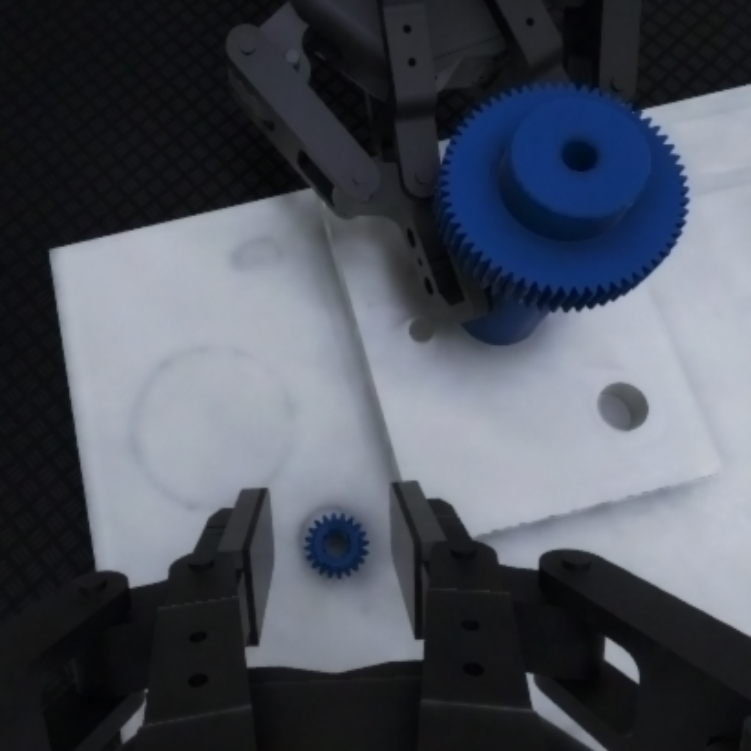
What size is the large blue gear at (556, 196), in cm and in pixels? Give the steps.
True span ≈ 6.3 cm
Opposite edges: (472, 281), (642, 111)
Span in pixels = √((642 − 472)² + (281 − 111)²) = 240 px
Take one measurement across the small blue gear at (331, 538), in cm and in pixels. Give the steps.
True span ≈ 2.1 cm
Opposite edges: (317, 520), (356, 571)
Span in pixels = √((356 − 317)² + (571 − 520)²) = 64 px
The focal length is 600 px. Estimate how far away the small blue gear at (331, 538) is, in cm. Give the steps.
Depth = focal length × true span / span in pixels = 600 × 2.1 / 64 = 19.7 cm
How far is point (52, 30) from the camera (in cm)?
28.2
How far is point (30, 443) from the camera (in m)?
0.233
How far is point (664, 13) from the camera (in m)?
0.273
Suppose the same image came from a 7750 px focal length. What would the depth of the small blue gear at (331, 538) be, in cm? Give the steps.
Depth = focal length × true span / span in pixels = 7750 × 2.1 / 64 = 254.3 cm
